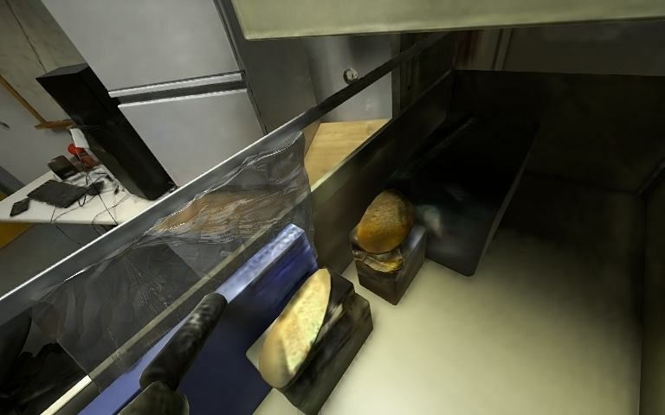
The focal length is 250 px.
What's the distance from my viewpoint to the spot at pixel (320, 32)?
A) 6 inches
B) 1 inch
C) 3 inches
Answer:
A
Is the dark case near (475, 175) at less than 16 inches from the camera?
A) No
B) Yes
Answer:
B
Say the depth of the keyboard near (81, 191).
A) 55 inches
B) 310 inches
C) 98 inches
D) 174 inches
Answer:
A
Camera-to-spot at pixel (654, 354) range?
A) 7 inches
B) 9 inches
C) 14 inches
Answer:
B
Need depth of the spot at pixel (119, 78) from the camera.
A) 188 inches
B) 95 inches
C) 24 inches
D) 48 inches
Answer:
C
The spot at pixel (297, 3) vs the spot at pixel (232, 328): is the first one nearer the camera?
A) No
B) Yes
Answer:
B
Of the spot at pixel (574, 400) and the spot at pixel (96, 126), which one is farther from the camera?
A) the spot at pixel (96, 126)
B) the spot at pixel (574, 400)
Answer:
A
